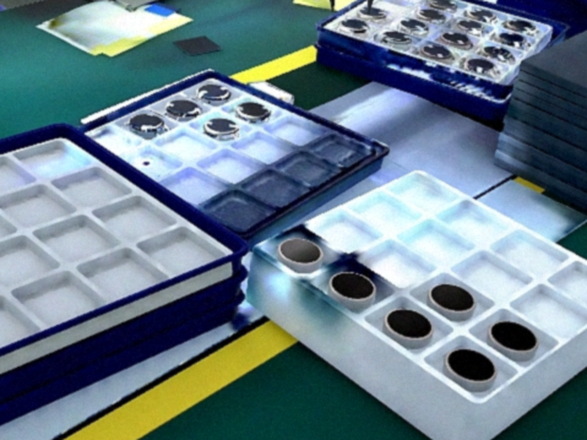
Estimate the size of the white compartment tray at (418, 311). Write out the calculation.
Actual size ≈ 27.7 cm
Opposite edges: (328, 210), (561, 384)
Size in the image = √((561 − 328)² + (384 − 210)²) = 291 px
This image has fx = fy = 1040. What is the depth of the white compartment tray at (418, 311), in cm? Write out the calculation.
Distance = focal length × actual size / size in the image = 1040 × 27.7 / 291 = 99.0 cm
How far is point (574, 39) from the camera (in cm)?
129.2
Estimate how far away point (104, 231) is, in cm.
97.7
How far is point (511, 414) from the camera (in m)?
0.90
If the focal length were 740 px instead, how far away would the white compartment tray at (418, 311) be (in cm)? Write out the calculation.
Distance = focal length × actual size / size in the image = 740 × 27.7 / 291 = 70.4 cm
